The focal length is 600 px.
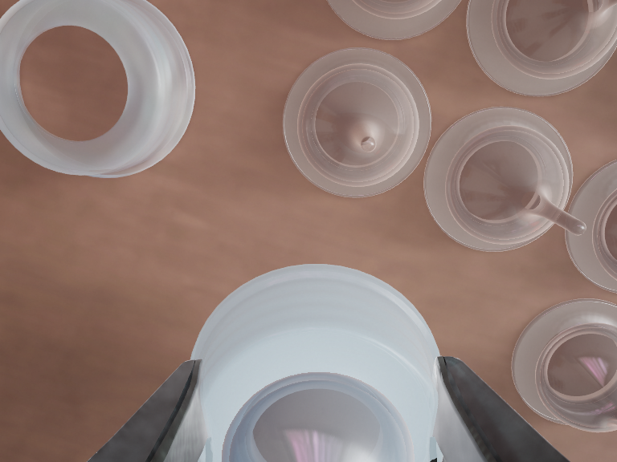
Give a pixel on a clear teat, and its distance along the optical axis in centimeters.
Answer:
(338, 108), 12.3 centimeters

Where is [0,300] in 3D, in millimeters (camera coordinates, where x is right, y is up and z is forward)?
(-81, -18, 158)

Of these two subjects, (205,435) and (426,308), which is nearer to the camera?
(205,435)

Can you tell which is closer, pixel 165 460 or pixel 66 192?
pixel 165 460

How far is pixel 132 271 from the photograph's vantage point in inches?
6.10

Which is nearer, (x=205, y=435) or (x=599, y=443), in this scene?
(x=205, y=435)

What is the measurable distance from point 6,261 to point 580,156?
145 mm

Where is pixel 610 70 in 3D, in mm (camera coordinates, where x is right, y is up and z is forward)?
(69, 37, 139)

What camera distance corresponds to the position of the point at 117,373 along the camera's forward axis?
6.37 inches

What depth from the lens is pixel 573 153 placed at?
14.4 cm

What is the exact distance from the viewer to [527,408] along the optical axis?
160 millimetres

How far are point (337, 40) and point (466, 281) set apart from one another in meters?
0.067

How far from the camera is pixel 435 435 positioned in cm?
8.7

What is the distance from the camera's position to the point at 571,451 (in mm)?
162

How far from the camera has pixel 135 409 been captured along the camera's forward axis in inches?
6.47

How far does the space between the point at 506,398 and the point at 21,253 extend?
13.2 centimetres

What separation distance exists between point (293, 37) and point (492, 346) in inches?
3.63

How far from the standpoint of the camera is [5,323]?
160 millimetres

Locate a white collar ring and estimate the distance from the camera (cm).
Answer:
(160,68), 12.5 cm
